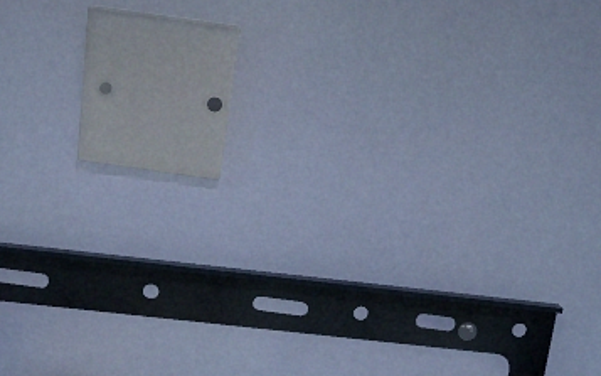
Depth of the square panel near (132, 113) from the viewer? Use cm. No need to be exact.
Somewhere near 57 centimetres.

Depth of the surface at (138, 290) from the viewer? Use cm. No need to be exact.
Somewhere near 60 centimetres.

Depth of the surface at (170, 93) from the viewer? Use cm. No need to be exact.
Somewhere near 57 centimetres.

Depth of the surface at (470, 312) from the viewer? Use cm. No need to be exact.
Somewhere near 61 centimetres.

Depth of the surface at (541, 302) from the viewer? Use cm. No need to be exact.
Somewhere near 61 centimetres.

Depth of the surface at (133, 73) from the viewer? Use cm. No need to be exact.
Somewhere near 56 centimetres.

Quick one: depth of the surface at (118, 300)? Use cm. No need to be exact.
About 60 centimetres from the camera.

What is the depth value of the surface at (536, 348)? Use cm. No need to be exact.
62 centimetres, roughly.

